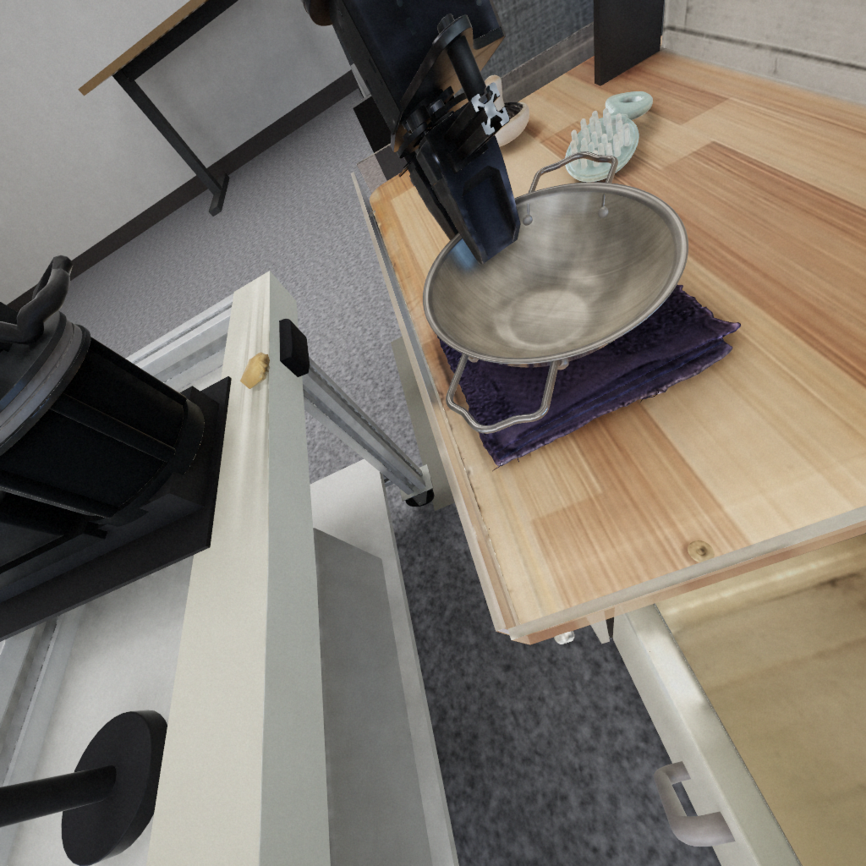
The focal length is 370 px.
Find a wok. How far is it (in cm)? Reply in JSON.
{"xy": [627, 251], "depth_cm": 15.7}
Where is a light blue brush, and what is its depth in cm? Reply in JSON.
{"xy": [610, 134], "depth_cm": 22.9}
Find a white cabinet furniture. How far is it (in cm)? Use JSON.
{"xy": [715, 764], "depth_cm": 15.2}
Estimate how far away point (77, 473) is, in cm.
18.6
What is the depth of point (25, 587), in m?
0.25
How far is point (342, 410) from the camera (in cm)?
48.9
